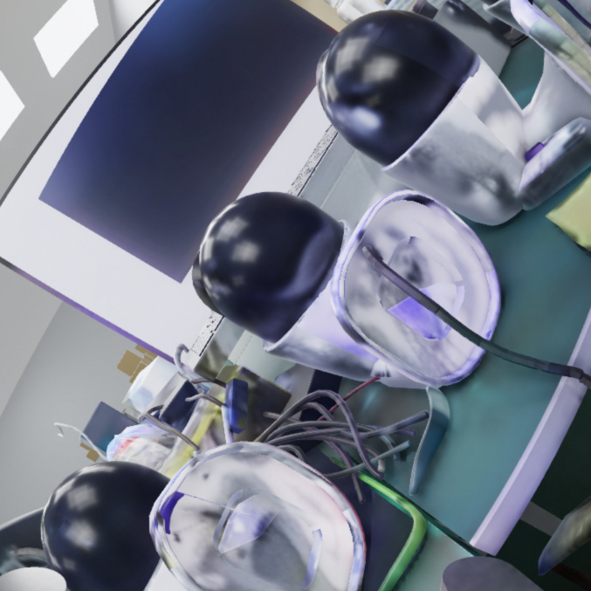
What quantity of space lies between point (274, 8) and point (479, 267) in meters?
0.521

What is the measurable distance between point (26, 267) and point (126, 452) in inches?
9.68

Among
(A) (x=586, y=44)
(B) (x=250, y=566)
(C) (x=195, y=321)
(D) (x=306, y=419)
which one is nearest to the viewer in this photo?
(B) (x=250, y=566)

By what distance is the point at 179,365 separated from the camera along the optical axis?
437mm

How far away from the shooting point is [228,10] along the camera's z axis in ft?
1.847

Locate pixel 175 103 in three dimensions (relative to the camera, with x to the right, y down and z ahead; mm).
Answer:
(-144, -240, 540)

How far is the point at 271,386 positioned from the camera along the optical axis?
0.389 m

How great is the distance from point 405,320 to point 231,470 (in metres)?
0.116

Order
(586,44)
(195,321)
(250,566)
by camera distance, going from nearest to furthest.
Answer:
(250,566) → (586,44) → (195,321)

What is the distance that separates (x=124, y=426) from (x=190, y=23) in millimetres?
1018

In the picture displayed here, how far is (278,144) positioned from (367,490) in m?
0.439

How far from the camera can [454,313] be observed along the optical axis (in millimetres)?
249

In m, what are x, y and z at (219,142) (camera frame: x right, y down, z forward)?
(-0.090, -0.187, 0.551)

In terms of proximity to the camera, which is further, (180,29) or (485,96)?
(180,29)

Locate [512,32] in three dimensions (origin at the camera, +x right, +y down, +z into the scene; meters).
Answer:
(0.270, -0.320, 0.476)

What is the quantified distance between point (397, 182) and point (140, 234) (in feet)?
0.960

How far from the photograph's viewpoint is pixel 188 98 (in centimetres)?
54.4

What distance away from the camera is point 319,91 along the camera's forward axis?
0.983ft

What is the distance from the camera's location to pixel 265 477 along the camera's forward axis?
228 mm

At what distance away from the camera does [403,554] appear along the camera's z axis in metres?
0.190

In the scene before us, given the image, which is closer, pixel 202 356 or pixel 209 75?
pixel 202 356

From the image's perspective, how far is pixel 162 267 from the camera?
52.6cm

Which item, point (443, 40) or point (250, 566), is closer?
point (250, 566)
